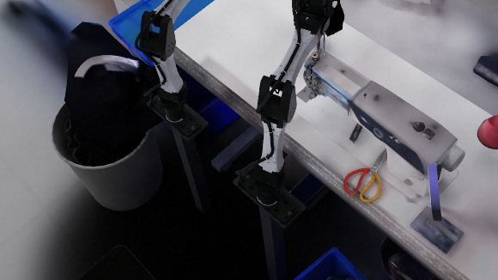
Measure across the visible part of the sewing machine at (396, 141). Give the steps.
True size ~ 56.0 cm
Edge pixels: (304, 67), (449, 183)
Size in the image = sqrt((449 - 304)**2 + (183 - 67)**2) = 186 px
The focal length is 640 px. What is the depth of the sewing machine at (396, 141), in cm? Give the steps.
Distance from the camera = focal length * true size / size in the image = 640 * 56.0 / 186 = 192.7 cm
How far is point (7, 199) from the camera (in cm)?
293.0
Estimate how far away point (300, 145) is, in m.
2.078
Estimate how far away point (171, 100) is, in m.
2.116
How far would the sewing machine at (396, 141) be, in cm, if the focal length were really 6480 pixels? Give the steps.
Distance from the camera = focal length * true size / size in the image = 6480 * 56.0 / 186 = 1951.0 cm
